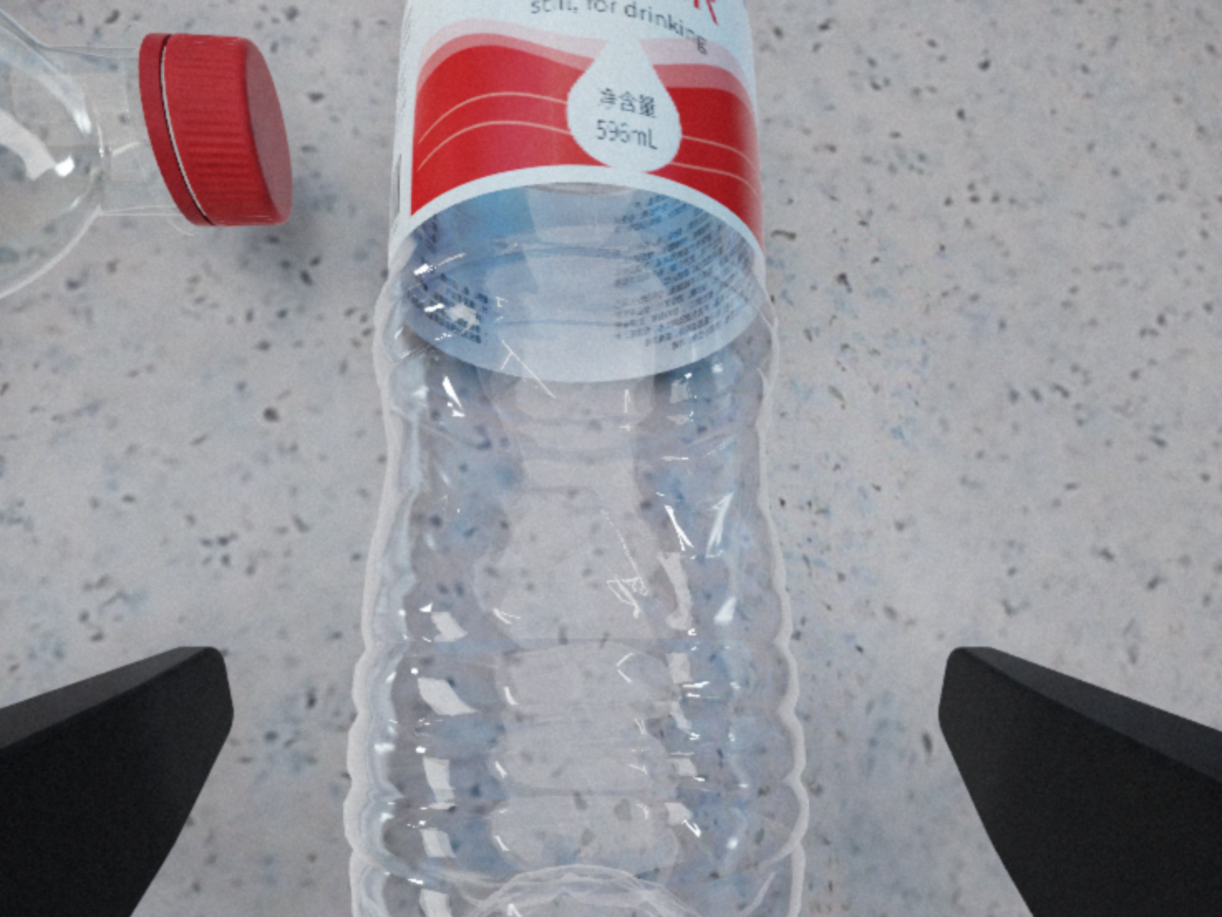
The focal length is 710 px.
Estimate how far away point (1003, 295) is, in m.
0.180
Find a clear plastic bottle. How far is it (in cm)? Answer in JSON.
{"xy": [561, 697], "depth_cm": 7.9}
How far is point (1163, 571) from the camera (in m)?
0.173
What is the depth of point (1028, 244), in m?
0.184
